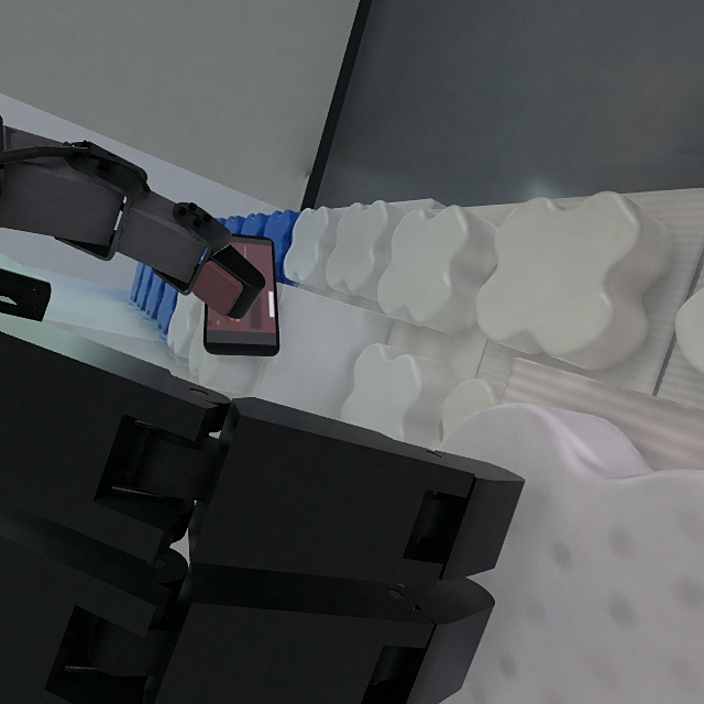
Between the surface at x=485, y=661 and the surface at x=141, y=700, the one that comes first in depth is the surface at x=141, y=700.
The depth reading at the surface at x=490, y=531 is 11.6 centimetres.
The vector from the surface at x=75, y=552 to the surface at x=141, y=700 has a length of 4.2 centimetres.
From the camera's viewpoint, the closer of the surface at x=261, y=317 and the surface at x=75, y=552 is the surface at x=75, y=552.
